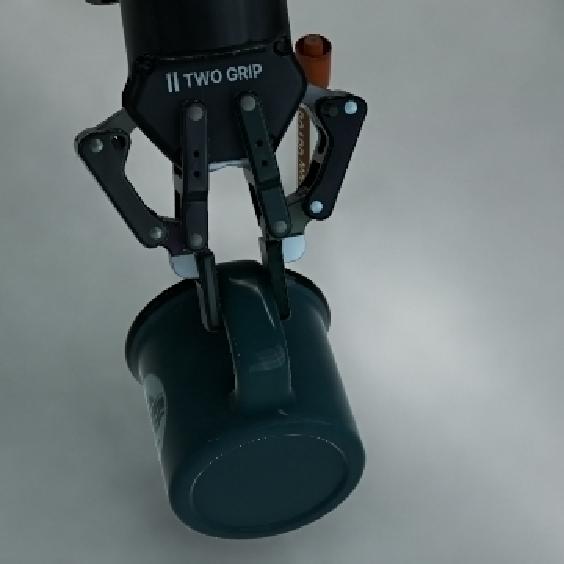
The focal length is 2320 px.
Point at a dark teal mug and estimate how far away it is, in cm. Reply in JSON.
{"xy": [221, 426], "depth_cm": 105.6}
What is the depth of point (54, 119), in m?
1.366
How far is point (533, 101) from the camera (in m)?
1.374
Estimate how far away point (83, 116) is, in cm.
136.7
